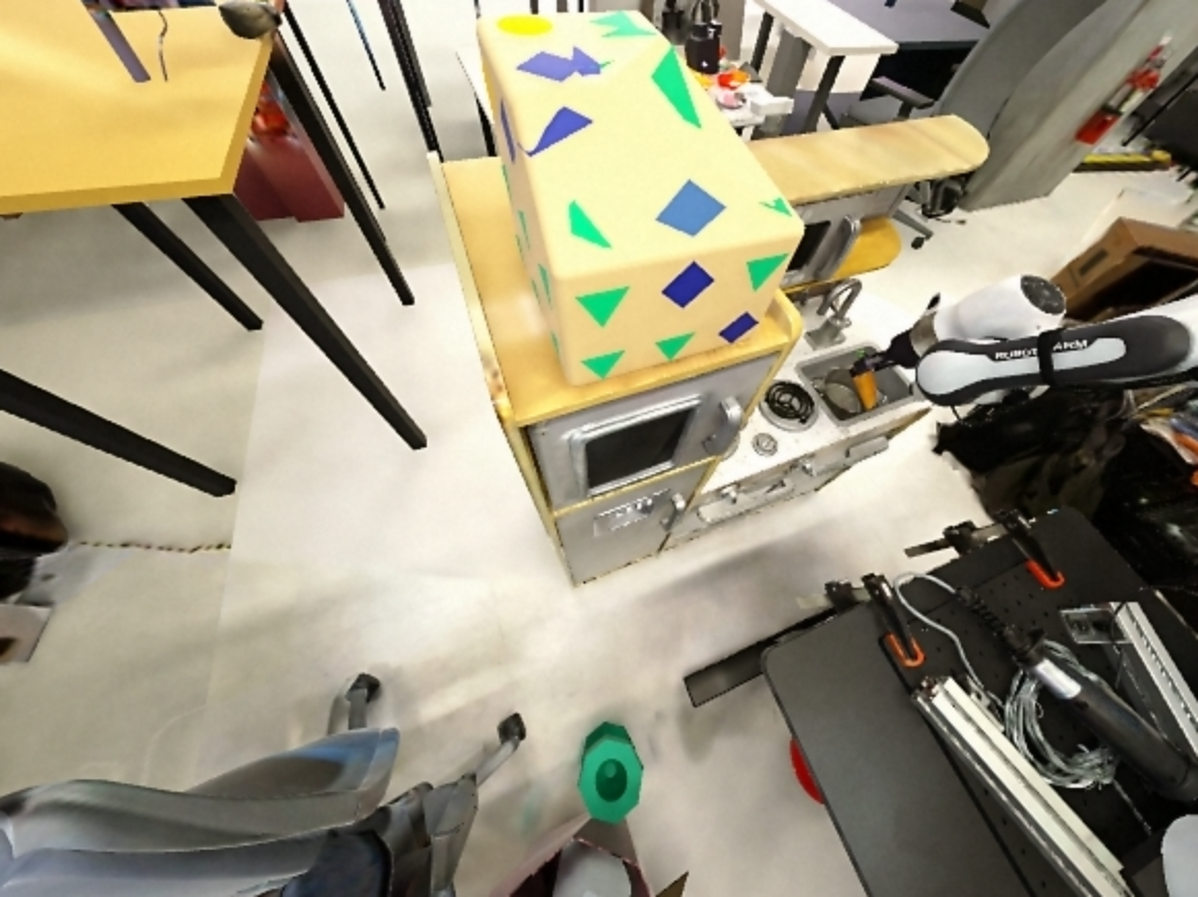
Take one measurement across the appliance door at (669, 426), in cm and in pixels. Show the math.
Real size ≈ 24.6 cm
Edges: (540, 468), (750, 401)
Size in pixels = sqrt((750 - 540)^2 + (468 - 401)^2) = 220 px
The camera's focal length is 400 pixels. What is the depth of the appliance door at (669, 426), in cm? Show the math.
Depth = focal length * real size / size in pixels = 400 * 24.6 / 220 = 44.7 cm
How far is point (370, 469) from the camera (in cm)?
130.8
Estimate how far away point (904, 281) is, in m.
2.030
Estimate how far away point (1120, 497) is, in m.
1.192
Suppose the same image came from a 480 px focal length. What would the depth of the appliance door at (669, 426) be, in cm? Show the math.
Depth = focal length * real size / size in pixels = 480 * 24.6 / 220 = 53.7 cm
